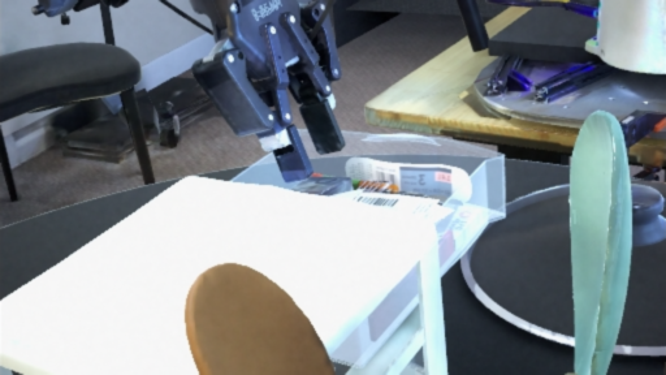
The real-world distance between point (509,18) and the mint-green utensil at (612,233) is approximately 1.248 m.
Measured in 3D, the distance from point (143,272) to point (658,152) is 0.708 m.
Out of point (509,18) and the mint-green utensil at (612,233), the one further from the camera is point (509,18).
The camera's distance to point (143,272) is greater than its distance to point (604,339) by 0.175 m.
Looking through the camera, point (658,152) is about 1.033 m away.
